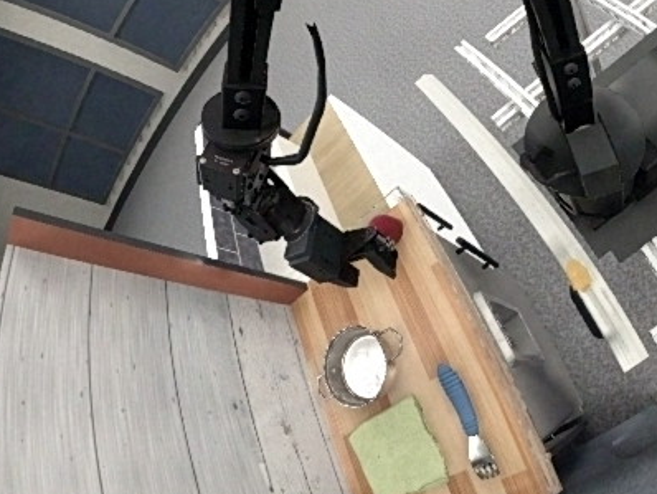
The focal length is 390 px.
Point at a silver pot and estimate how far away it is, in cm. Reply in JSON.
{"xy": [360, 372], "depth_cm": 47.6}
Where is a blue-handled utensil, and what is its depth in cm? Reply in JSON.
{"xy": [448, 384], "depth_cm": 38.0}
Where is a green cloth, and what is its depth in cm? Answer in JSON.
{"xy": [398, 466], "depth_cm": 40.6}
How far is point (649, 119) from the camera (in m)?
0.243
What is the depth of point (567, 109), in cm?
21.4
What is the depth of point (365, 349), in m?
0.478
